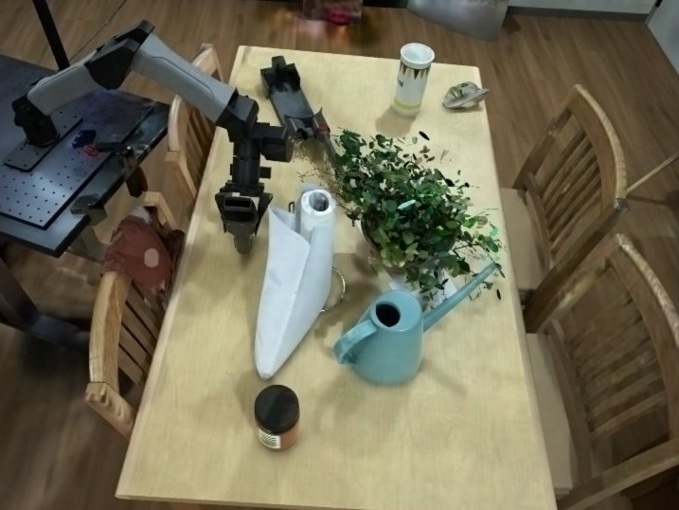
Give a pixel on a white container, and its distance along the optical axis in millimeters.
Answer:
(419, 73), 1431 millimeters

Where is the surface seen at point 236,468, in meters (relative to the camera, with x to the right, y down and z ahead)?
(-0.178, 0.368, 0.952)

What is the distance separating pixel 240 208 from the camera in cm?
107.6

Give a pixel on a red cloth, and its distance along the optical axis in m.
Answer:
[143, 244], 1.070 m

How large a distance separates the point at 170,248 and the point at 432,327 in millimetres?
572

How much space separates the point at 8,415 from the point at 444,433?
55.28 inches

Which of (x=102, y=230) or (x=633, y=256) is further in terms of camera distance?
(x=102, y=230)

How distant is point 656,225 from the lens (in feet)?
7.76

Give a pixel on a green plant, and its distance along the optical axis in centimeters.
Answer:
(396, 225), 105.4 centimeters

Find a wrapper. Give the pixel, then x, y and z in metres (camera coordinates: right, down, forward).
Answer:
(452, 100), at (0.324, -0.444, 1.570)

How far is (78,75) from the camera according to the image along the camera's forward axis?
1065 mm

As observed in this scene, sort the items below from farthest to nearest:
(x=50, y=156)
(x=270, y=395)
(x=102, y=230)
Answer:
1. (x=102, y=230)
2. (x=50, y=156)
3. (x=270, y=395)

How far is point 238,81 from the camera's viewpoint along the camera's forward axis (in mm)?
1586

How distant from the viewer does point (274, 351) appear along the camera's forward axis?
102.1 cm

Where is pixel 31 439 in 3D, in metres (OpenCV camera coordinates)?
(-0.925, 0.554, 1.668)

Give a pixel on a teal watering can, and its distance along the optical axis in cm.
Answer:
(392, 344), 96.5 cm

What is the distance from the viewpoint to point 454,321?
1.16 meters

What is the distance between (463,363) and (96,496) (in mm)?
1164

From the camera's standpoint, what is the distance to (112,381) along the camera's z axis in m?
0.95

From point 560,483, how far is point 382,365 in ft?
1.94

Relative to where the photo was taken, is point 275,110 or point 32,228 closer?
point 32,228

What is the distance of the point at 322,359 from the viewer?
42.66 inches
